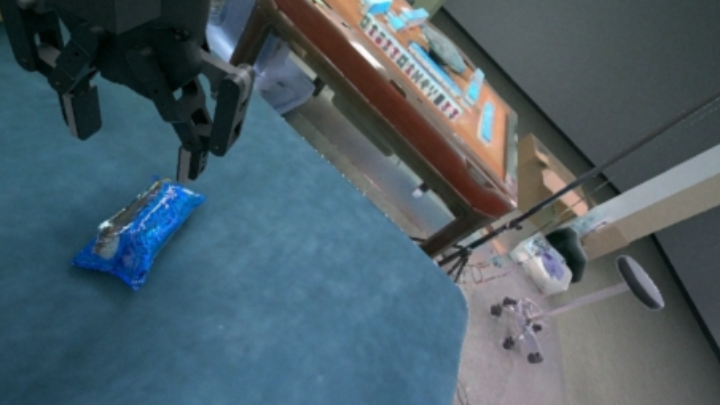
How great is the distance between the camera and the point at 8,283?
24.0 cm

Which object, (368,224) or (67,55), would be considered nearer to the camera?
(67,55)

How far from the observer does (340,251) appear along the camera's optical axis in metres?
0.467

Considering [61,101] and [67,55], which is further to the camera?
[61,101]

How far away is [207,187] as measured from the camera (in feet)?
1.288

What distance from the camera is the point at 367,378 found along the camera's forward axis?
0.382m

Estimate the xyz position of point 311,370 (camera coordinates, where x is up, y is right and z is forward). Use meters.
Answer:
(-0.178, -0.052, 0.347)

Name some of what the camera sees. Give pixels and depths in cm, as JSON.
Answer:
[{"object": "blue snack packet", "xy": [129, 235], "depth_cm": 27.7}]

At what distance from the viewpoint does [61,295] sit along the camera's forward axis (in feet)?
0.837

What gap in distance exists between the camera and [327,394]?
13.52 inches

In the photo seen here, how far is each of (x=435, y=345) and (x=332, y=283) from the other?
0.184 metres

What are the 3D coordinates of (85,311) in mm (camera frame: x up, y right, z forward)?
(-88, -222, 259)

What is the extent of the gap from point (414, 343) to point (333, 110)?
6.204ft

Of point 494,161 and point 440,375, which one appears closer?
point 440,375

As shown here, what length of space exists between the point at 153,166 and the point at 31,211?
0.375 ft

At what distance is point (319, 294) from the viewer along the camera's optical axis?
0.406 metres

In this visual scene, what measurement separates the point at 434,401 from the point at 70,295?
40.7 cm

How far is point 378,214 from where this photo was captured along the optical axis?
22.36 inches
